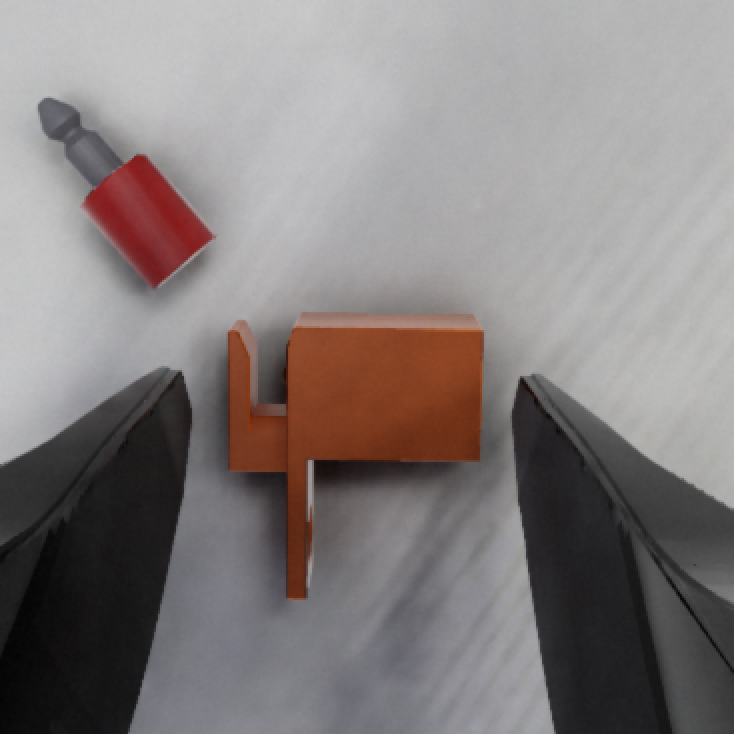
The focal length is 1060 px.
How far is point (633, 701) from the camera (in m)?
0.10
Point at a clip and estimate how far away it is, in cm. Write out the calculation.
Pixel: (417, 379)
Edges: (228, 456), (480, 456)
Size in the image = 480 - 228 = 252 px
Physical size ≈ 3.8 cm
Depth = focal length * physical size / size in the image = 1060 * 3.8 / 252 = 16.0 cm
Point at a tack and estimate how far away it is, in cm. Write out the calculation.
Pixel: (157, 223)
Edges: (41, 100), (186, 263)
Size in the image = sqrt((186 - 41)^2 + (263 - 100)^2) = 218 px
Physical size ≈ 3.2 cm
Depth = focal length * physical size / size in the image = 1060 * 3.2 / 218 = 15.6 cm
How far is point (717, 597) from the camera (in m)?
0.07
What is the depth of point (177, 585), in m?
0.17
